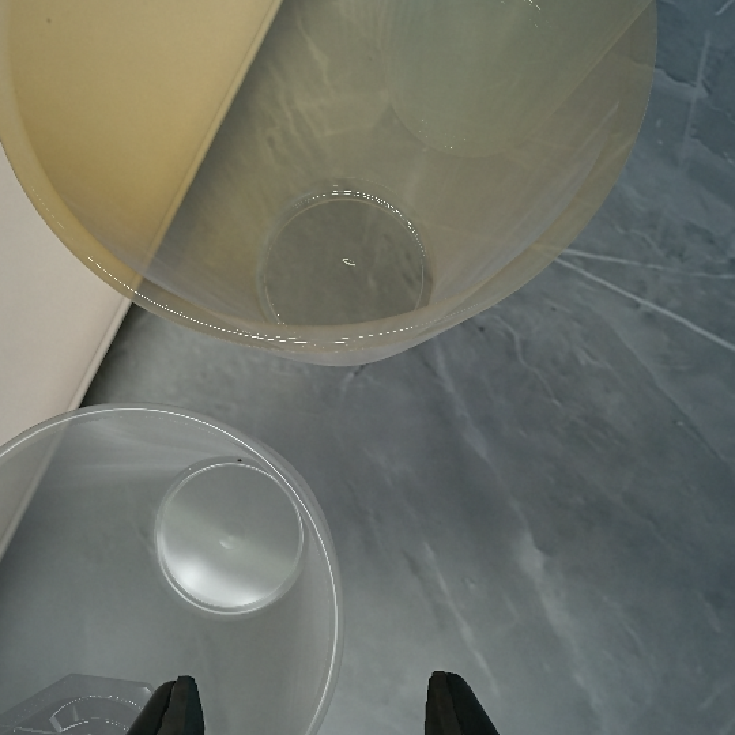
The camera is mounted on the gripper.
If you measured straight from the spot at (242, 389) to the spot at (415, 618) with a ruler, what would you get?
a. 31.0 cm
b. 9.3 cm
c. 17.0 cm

b

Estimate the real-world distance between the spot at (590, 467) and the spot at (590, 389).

2.5 cm

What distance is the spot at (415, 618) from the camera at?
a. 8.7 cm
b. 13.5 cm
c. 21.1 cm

c

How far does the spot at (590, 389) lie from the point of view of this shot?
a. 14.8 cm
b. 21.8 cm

b

